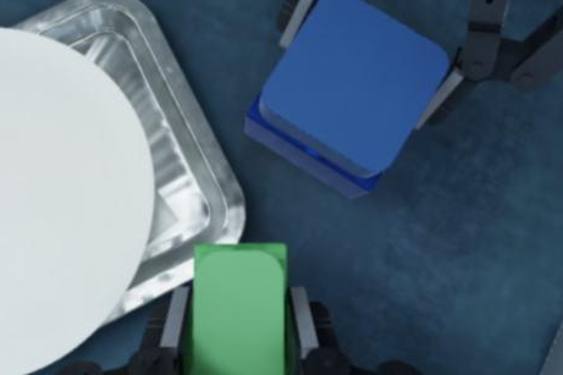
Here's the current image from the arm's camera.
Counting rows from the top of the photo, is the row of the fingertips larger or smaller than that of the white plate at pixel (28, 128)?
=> larger
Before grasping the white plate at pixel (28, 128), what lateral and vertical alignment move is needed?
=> left: 131 mm and up: 29 mm
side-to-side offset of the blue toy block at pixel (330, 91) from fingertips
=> right: 36 mm
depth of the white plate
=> 332 mm
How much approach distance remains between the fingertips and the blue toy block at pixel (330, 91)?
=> 54 mm
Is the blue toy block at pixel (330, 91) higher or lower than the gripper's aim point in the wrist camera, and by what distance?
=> up: 71 mm
